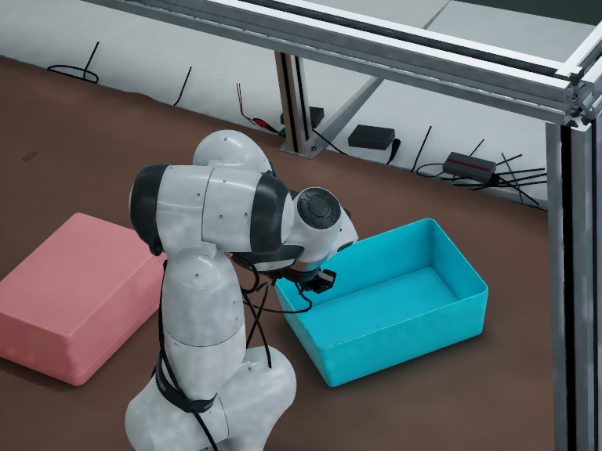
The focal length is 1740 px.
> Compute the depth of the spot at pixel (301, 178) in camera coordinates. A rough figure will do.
11 ft
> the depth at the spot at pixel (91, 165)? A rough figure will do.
12 ft
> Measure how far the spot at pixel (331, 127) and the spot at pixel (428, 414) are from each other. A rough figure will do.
3 ft
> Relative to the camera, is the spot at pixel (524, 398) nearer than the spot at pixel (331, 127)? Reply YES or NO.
YES
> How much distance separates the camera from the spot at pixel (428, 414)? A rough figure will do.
10 ft
